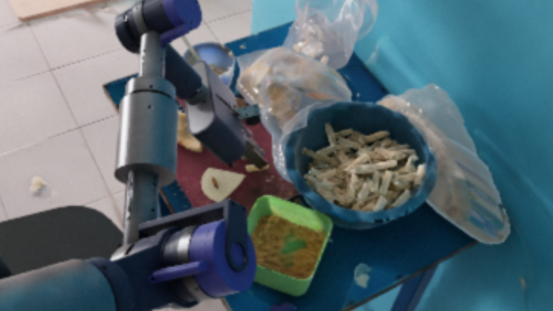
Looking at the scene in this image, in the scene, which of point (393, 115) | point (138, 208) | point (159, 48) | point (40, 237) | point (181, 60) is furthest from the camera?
point (40, 237)

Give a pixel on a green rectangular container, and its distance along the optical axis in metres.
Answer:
[281, 209], 1.002 metres

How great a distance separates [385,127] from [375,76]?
203mm

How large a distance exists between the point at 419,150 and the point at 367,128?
0.339 feet

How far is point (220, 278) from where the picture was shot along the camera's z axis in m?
0.602

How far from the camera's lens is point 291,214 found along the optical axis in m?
1.002

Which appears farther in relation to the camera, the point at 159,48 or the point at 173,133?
the point at 159,48

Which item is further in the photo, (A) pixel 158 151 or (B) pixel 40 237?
(B) pixel 40 237

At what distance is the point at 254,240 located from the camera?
99.3 centimetres

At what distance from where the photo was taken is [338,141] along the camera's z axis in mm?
1089

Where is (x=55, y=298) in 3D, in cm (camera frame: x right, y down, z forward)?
(-16.7, 10.8, 47.9)

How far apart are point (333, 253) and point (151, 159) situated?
1.296 feet

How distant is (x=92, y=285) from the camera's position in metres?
0.513

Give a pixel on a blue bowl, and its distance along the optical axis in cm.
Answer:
(350,113), 108.7 cm

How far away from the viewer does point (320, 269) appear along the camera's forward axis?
98.4 cm

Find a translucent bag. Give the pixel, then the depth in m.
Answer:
[455,151], 1.012 m

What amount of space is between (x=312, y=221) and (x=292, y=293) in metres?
0.118

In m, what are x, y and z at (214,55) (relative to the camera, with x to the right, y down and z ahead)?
(-0.117, -0.188, 1.212)

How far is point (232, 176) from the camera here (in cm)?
107.8

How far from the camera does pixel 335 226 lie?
3.399 feet
